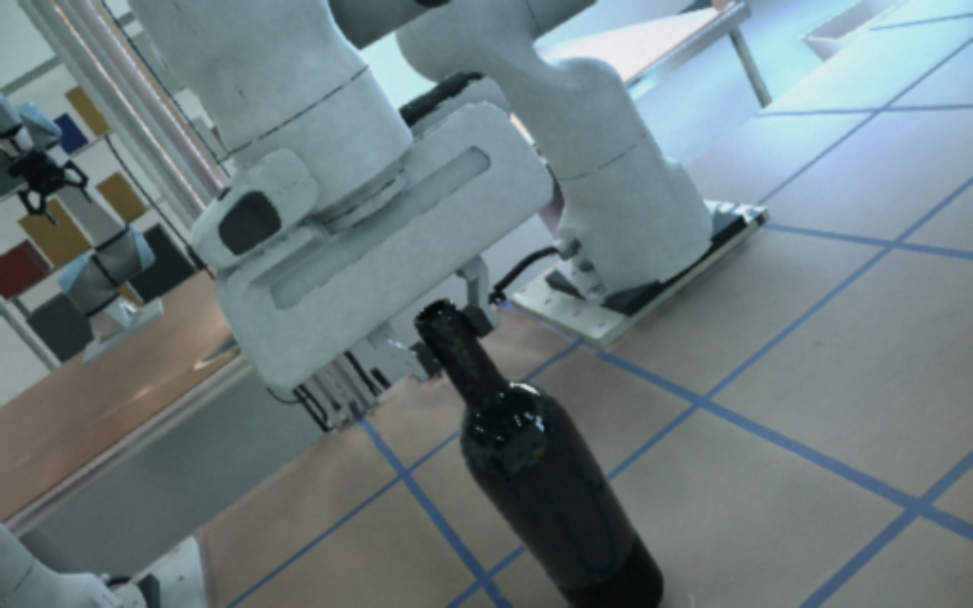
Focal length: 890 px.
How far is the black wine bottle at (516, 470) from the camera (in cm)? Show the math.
True span: about 7.1 cm
Opposite edges: (481, 491), (581, 433)
Span in pixels = sqrt((581 - 481)^2 + (491 - 433)^2) = 116 px
Distance = focal length * true span / span in pixels = 890 * 7.1 / 116 = 54.5 cm
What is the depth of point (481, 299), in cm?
52.3
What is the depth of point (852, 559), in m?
0.552
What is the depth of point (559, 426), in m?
0.534
